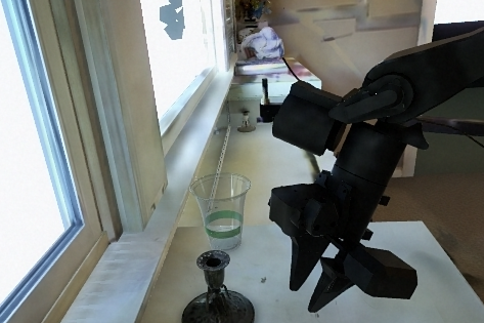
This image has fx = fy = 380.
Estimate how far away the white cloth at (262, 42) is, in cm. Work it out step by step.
Physical size: about 22.2 cm
Edges: (241, 44), (282, 41)
Size in the image = sqrt((282 - 241)^2 + (44 - 41)^2) = 41 px
Distance = focal length * physical size / size in the image = 380 * 22.2 / 41 = 205.8 cm
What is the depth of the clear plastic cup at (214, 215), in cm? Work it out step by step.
Physical size: about 12.2 cm
Edges: (210, 245), (222, 172)
Size in the image = sqrt((222 - 210)^2 + (245 - 172)^2) = 74 px
Distance = focal length * physical size / size in the image = 380 * 12.2 / 74 = 62.6 cm
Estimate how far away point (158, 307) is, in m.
0.516
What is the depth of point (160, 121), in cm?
89.9
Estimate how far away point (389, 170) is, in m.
0.372
